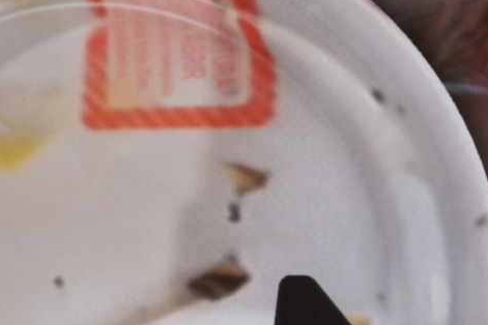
* **fingertip move to point (238, 142) (L/R, U/D, F/B):** 0.7 cm to the left, 0.0 cm up, 4.7 cm forward.
* **TCP line-up move for point (302, 114):** 0.8 cm to the right, 0.6 cm up.
* **point (126, 155) sideways distance from gripper:** 3.2 cm to the left.
* **end effector to point (126, 155) axial:** 4.6 cm.
